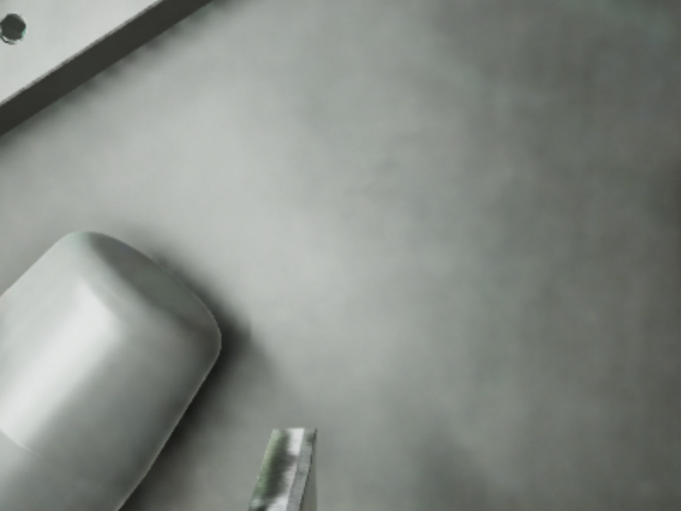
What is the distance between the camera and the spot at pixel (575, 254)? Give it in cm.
Close to 21.0 cm.
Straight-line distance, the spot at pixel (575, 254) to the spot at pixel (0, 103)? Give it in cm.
That's roughly 13.1 cm.
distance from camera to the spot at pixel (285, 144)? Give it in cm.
Roughly 22.0 cm from the viewpoint.
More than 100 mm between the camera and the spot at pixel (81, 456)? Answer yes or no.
yes
